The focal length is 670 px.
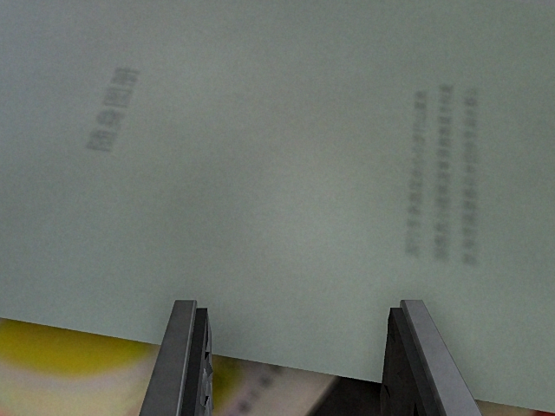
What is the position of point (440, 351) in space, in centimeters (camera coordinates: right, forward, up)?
(2.6, 10.8, -2.3)

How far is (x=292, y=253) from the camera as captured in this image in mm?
157

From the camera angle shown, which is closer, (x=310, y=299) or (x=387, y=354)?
(x=387, y=354)

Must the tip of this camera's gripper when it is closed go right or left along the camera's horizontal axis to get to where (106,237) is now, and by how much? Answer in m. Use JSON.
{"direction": "left", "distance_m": 0.044}

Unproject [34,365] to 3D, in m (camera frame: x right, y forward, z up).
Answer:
(-0.054, 0.147, -0.035)

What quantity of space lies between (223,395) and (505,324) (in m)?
0.06

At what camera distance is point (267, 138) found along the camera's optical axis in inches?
6.88

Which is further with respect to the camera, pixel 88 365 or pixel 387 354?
pixel 88 365

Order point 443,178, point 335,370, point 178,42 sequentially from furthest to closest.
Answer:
point 178,42 > point 443,178 > point 335,370

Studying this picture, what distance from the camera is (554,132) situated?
0.589ft

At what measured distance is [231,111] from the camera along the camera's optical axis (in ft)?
0.59

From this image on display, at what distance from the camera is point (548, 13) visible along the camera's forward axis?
20.4cm

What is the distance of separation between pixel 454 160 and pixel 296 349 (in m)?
0.07

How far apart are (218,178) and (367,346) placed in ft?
0.18

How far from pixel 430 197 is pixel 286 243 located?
3.8 centimetres

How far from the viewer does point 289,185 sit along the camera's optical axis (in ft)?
0.55

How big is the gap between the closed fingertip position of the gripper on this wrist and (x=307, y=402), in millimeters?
22

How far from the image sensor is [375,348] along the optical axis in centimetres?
14.6

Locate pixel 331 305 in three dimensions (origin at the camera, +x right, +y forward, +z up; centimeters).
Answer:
(1.2, 15.1, -2.2)

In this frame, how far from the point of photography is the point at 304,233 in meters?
0.16

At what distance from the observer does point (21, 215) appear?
160 millimetres

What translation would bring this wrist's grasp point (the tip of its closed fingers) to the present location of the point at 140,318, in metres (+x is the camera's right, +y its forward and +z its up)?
(-0.034, 0.021, 0.004)

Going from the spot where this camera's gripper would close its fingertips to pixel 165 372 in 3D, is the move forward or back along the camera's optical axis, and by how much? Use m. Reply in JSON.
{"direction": "back", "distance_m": 0.024}

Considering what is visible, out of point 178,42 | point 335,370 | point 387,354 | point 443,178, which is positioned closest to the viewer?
point 387,354

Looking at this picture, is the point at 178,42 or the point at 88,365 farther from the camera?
the point at 178,42

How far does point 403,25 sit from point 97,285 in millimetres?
116
